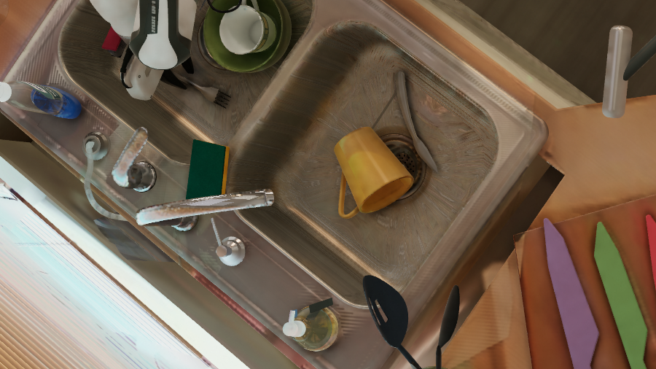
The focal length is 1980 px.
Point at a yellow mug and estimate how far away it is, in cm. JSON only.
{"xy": [360, 160], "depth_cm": 333.9}
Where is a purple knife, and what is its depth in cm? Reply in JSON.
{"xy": [563, 274], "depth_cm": 309.0}
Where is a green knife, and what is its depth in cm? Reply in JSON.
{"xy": [630, 328], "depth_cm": 305.8}
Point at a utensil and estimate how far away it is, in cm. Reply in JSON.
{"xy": [448, 324], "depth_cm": 294.8}
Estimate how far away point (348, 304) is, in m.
3.238
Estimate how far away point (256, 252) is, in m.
3.286
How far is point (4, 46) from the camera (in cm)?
342.9
